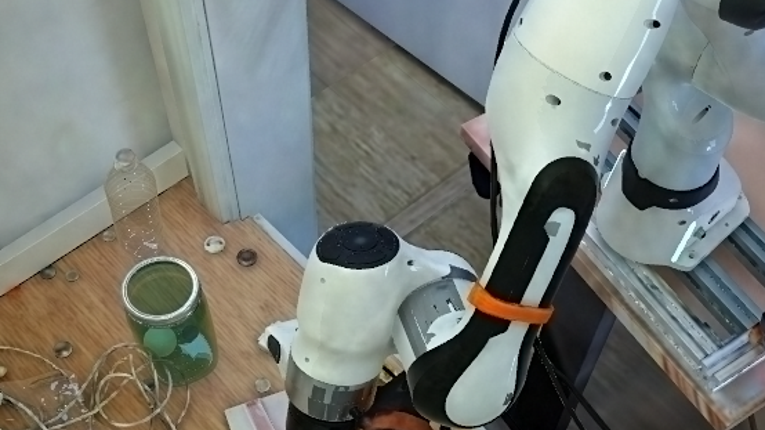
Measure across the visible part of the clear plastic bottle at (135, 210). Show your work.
Actual span ≈ 5.7 cm
Endpoints: (112, 215), (158, 207)
Span in pixels = √((158 - 112)² + (215 - 207)²) = 47 px
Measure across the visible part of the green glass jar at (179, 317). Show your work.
Actual span ≈ 9.3 cm
Endpoints: (132, 336), (208, 306)
Span in pixels = √((208 - 132)² + (336 - 306)²) = 82 px
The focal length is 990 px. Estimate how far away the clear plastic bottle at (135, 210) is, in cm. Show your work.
Depth = focal length × actual span / span in pixels = 990 × 5.7 / 47 = 120.1 cm
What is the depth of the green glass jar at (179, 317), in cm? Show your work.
Depth = focal length × actual span / span in pixels = 990 × 9.3 / 82 = 112.3 cm
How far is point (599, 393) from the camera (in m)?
2.122
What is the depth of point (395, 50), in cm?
257.3
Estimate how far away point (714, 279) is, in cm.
136.3
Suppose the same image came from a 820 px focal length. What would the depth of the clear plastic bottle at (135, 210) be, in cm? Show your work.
Depth = focal length × actual span / span in pixels = 820 × 5.7 / 47 = 99.4 cm
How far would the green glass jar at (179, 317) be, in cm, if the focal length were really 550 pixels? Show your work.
Depth = focal length × actual span / span in pixels = 550 × 9.3 / 82 = 62.4 cm
